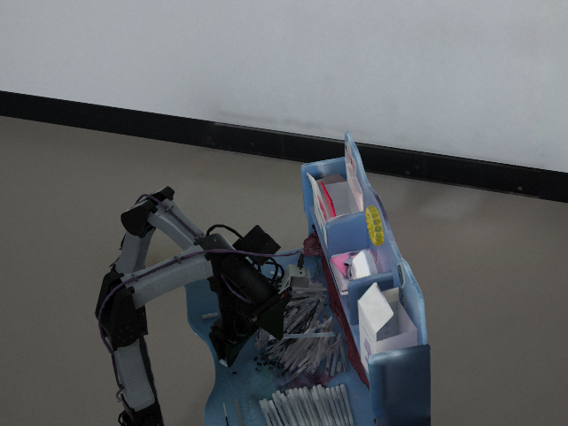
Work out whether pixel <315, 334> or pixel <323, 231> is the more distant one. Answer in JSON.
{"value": "pixel <323, 231>"}

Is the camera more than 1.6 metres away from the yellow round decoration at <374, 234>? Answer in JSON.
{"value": true}

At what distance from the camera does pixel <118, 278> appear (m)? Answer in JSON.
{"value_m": 2.2}

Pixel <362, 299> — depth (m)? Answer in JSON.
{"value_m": 2.3}

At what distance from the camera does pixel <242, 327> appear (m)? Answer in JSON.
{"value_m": 2.5}

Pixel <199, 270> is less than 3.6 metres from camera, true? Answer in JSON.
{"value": true}

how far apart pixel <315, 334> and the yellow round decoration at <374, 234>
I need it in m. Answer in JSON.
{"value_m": 0.3}

